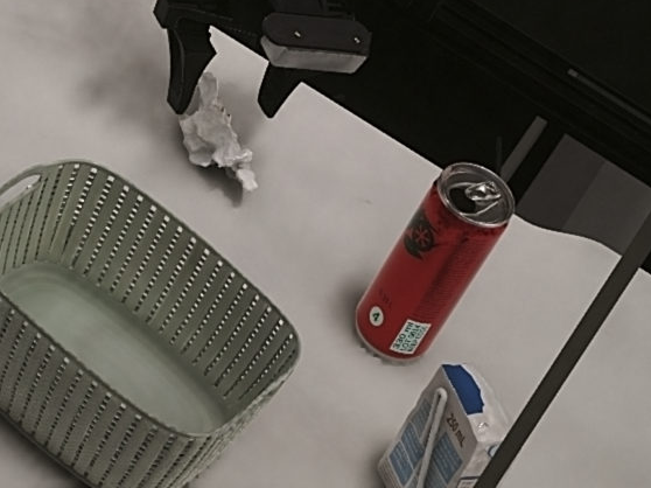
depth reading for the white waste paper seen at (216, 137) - 6.9 feet
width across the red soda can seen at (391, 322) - 0.2 feet
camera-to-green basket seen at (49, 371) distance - 6.0 feet
